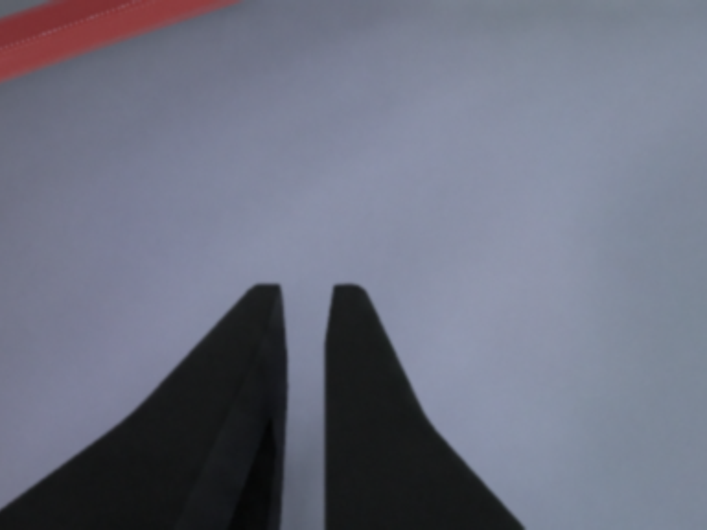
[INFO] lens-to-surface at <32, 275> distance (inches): 6.8
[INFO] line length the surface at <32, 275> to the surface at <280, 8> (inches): 2.7
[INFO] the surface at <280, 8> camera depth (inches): 7.6
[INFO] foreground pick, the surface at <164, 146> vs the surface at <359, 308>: surface at <359, 308>
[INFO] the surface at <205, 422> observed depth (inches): 2.9
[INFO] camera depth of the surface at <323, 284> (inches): 6.8
